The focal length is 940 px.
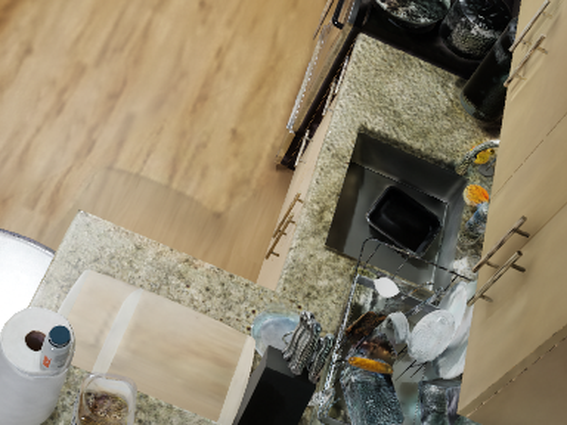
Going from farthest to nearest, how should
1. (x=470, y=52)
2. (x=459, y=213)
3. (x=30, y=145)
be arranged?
(x=30, y=145) > (x=470, y=52) > (x=459, y=213)

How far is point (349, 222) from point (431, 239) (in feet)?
0.862

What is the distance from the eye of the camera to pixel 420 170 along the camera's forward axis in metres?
3.002

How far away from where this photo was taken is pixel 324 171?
2.803m

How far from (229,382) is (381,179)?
1.029 meters

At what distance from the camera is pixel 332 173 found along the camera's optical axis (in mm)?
2811

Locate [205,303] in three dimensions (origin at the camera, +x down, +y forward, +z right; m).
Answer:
(0.236, 2.429, -0.201)

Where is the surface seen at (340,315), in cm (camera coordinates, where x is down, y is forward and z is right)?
(27.6, 252.2, 15.3)

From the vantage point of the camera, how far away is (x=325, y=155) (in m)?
2.841

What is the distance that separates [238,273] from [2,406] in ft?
5.565

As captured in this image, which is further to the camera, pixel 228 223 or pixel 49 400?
pixel 228 223

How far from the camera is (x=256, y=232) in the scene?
3.649 meters

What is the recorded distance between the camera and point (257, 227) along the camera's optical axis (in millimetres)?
3663

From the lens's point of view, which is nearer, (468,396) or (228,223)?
(468,396)

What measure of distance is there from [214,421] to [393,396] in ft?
1.431

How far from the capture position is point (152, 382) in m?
2.233

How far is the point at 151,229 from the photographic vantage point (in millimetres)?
3505
